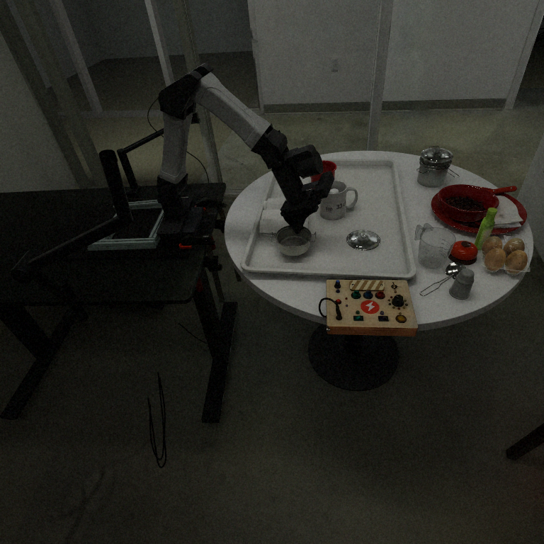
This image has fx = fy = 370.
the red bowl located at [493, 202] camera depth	1.072 m.
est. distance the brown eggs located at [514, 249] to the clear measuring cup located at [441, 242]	0.161 m.
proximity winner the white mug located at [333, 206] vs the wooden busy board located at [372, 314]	The wooden busy board.
